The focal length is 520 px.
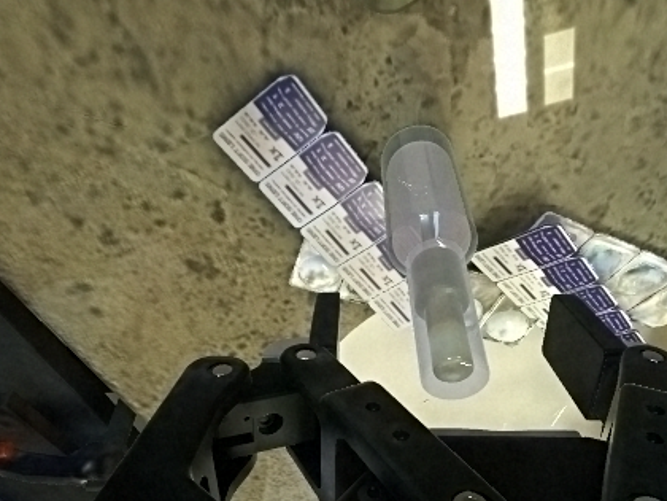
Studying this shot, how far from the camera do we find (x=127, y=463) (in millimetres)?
83

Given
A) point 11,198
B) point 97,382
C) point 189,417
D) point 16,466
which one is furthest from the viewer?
point 97,382

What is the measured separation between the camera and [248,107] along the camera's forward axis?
230 millimetres

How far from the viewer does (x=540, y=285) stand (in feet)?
0.90

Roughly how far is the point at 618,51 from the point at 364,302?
6.64 inches

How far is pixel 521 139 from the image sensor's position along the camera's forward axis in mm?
242

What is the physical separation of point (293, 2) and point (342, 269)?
122 millimetres

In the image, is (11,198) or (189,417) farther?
(11,198)

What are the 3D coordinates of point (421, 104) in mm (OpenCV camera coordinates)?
(38, -60, 234)

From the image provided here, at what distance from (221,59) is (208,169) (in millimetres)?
51

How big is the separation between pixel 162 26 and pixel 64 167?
88 mm

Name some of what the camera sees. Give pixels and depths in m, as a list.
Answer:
- small clear bottle [415, 170]: 0.208 m

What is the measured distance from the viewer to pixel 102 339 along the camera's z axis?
333 mm

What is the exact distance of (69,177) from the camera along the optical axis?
261mm

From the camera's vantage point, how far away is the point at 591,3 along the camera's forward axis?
209 mm

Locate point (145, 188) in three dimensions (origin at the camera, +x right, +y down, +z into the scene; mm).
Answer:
(-93, -28, 264)

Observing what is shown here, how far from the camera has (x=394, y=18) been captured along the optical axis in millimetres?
214

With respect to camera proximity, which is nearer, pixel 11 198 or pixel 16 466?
pixel 11 198
